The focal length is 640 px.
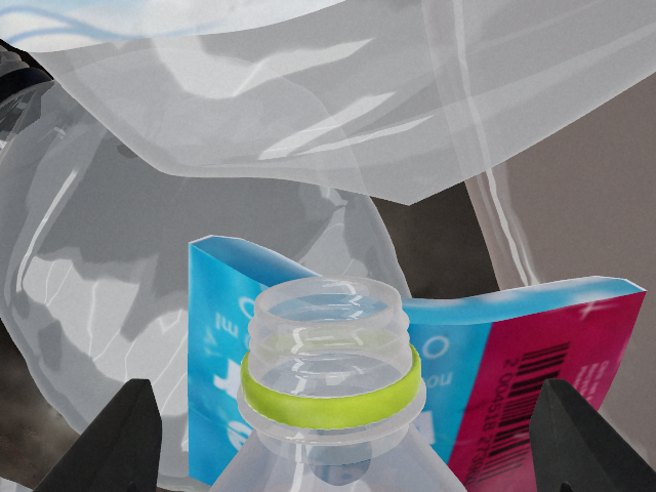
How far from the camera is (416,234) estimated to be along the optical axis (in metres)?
0.19

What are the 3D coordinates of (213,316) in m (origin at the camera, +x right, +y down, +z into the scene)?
(-0.024, 0.015, 0.134)

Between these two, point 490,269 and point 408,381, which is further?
point 490,269

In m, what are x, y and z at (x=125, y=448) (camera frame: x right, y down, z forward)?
(-0.028, 0.028, 0.089)

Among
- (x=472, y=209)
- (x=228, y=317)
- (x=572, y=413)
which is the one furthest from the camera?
(x=472, y=209)

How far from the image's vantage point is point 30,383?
0.653ft

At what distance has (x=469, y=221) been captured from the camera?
7.34 inches

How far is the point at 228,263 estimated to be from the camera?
12.8 cm

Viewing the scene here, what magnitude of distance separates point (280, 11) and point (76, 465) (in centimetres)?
7.4

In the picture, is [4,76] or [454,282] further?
[454,282]

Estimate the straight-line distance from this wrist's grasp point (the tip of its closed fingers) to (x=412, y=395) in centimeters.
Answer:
1.1

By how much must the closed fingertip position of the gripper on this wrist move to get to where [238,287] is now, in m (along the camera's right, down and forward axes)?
(-0.021, -0.017, 0.023)

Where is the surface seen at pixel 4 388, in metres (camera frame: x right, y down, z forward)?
(-0.101, 0.044, 0.200)

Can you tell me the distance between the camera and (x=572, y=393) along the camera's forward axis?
95 millimetres

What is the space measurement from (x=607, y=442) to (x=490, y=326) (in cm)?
4.6

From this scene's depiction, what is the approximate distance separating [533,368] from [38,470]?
15.9 cm

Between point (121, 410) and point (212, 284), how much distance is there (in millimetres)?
44

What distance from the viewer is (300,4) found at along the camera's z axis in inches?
4.09

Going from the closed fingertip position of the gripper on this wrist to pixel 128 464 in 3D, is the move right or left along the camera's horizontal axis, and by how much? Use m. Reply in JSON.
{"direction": "left", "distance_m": 0.031}

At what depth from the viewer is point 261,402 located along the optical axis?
0.10 metres

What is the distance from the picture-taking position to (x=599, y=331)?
0.14 meters

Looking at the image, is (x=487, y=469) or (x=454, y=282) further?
(x=454, y=282)

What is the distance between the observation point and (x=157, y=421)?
0.10 meters

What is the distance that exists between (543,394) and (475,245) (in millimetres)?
91

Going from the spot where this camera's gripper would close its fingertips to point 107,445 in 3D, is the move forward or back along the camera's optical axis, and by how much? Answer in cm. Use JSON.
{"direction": "back", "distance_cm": 2.1}

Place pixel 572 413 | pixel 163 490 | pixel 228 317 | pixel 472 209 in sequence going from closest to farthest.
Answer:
pixel 572 413
pixel 228 317
pixel 472 209
pixel 163 490
